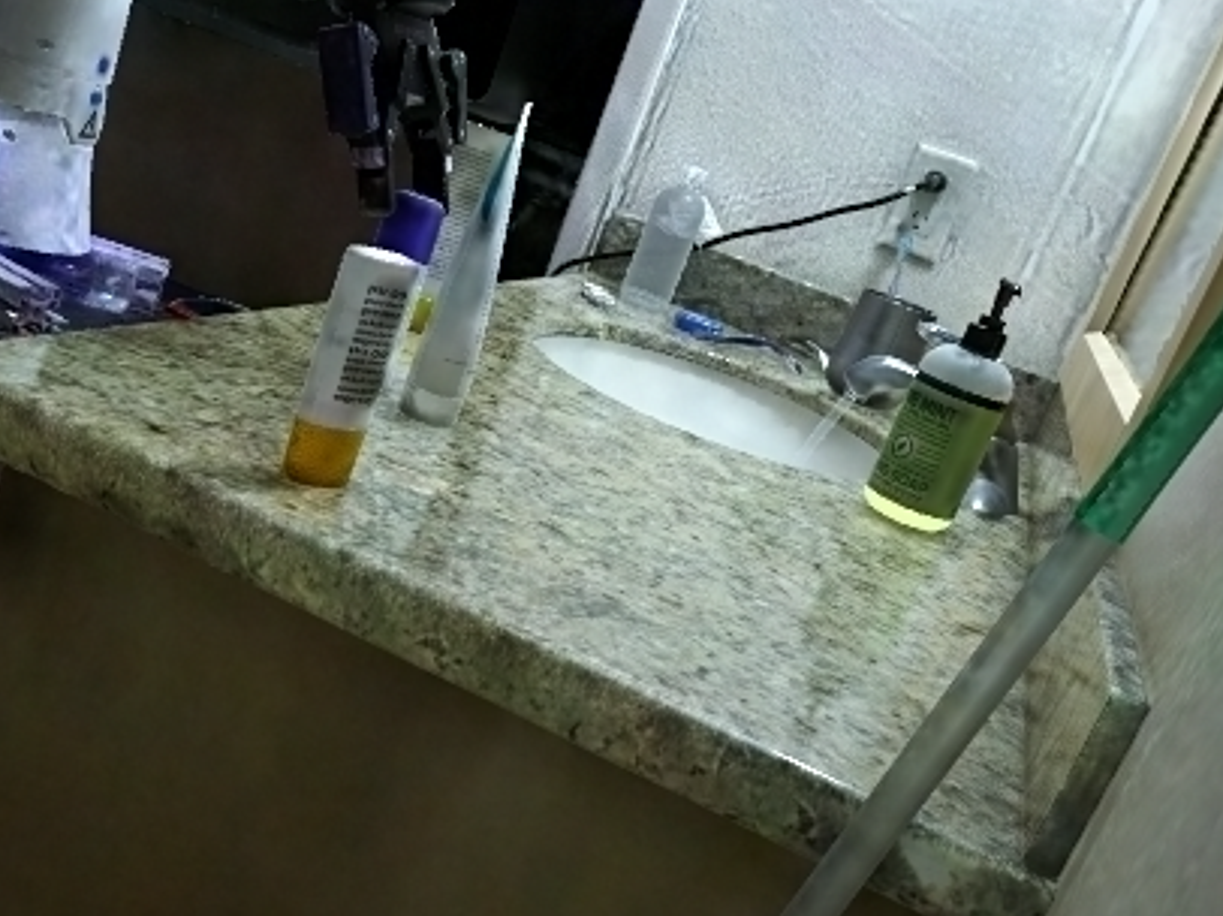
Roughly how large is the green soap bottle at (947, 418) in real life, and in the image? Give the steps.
Actual span ≈ 12.7 cm
Edges: (900, 521), (977, 355)
Apparent span = √((977 - 900)² + (521 - 355)²) = 183 px
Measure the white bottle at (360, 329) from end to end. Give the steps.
Actual span ≈ 8.7 cm
Edges: (328, 427), (386, 250)
Apparent span = √((386 - 328)² + (427 - 250)²) = 186 px
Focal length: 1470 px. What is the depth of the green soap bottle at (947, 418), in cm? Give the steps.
Depth = focal length · actual span / apparent span = 1470 · 12.7 / 183 = 102.0 cm
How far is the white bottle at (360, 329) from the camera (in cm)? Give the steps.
Depth = focal length · actual span / apparent span = 1470 · 8.7 / 186 = 68.8 cm
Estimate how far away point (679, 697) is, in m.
0.619
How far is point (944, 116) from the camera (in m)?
1.628
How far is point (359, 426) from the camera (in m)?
0.712
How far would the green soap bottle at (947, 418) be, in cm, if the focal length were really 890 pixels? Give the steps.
Depth = focal length · actual span / apparent span = 890 · 12.7 / 183 = 61.8 cm
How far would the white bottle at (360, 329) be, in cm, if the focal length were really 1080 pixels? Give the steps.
Depth = focal length · actual span / apparent span = 1080 · 8.7 / 186 = 50.5 cm
